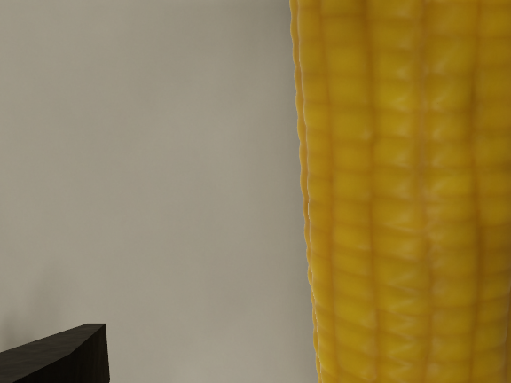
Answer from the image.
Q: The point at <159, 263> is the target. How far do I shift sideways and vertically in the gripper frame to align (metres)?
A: 0.06m to the left, then 0.03m down
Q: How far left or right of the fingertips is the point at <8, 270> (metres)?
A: 0.13m to the left
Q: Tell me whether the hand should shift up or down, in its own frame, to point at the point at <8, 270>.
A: down
